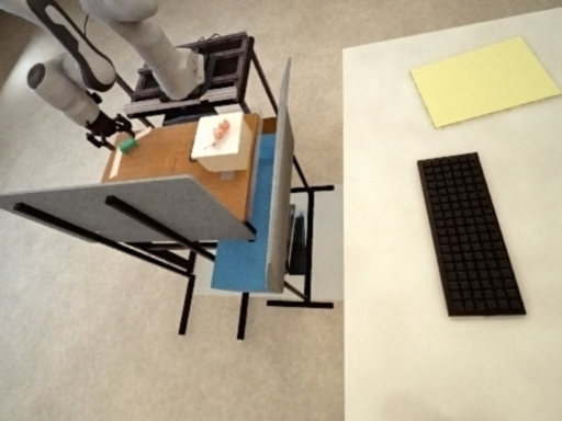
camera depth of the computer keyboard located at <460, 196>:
68 cm
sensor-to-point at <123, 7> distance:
85 cm
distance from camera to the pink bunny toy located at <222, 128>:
89 cm
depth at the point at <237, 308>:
149 cm
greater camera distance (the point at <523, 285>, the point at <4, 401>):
the point at <4, 401>
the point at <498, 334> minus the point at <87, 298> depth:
-118 cm
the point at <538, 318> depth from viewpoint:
57 cm
